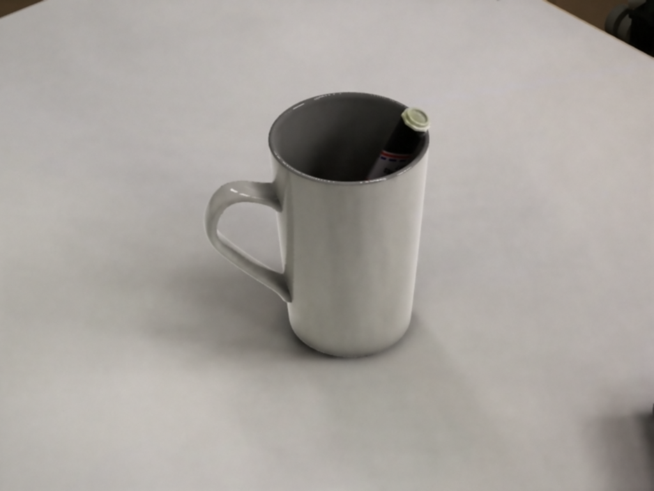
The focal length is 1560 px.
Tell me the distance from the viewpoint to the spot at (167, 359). About 87.3 centimetres.
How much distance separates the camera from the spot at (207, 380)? About 86.0 centimetres.
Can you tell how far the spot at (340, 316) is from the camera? About 84.9 centimetres.
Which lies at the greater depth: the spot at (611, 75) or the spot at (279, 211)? The spot at (611, 75).
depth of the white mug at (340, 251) About 81.6 centimetres.
